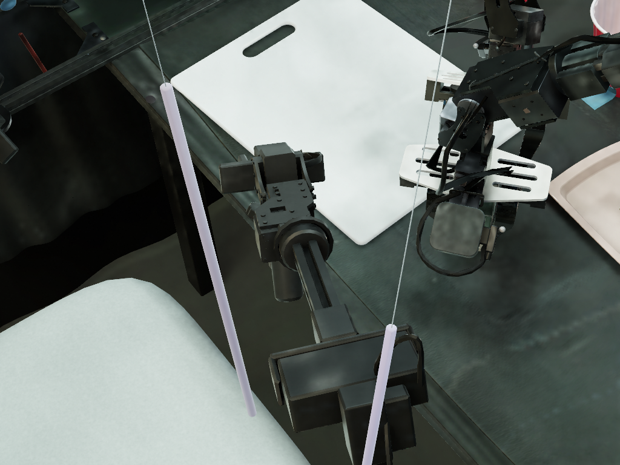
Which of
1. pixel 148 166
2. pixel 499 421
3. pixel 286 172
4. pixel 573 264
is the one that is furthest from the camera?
pixel 148 166

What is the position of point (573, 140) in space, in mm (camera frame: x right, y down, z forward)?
(309, -108, 1383)

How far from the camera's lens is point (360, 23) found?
60.07 inches

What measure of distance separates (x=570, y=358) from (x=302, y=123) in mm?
438

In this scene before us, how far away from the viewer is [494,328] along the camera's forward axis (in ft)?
4.026

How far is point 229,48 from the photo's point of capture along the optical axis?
1.511 metres

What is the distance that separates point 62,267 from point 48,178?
0.285m

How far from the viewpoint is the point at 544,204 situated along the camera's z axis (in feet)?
3.872

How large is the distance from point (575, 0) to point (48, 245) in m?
1.030

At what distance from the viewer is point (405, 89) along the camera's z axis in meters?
1.446

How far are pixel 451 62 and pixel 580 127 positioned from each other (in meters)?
0.187

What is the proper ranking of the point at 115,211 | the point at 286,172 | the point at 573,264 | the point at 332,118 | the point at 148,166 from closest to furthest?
the point at 286,172 → the point at 573,264 → the point at 332,118 → the point at 148,166 → the point at 115,211

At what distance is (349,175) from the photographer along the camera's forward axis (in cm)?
136.5

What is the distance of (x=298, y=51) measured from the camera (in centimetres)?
150.1

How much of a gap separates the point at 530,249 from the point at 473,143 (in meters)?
0.218

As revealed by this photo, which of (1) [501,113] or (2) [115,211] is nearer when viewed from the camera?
(1) [501,113]

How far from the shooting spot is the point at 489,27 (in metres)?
1.212

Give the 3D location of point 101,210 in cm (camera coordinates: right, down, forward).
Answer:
(-37.8, -4.0, 213.2)

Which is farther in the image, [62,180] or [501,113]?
[62,180]

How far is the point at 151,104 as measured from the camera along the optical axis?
57.72 inches

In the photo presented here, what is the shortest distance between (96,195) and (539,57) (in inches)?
44.50

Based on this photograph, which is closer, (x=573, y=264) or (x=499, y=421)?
(x=499, y=421)

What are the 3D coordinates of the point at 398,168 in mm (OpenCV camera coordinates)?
(103, -74, 1367)
